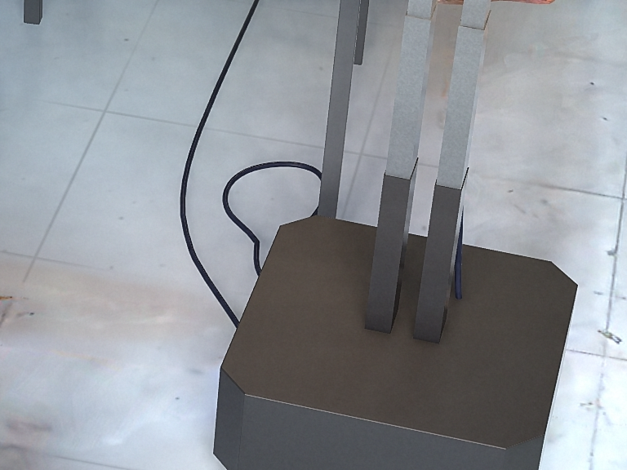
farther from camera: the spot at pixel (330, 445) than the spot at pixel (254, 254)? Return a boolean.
False
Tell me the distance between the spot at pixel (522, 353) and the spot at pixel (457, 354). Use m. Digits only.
0.13
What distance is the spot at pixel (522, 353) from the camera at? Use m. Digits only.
4.39
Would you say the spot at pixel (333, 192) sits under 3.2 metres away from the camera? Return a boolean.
False
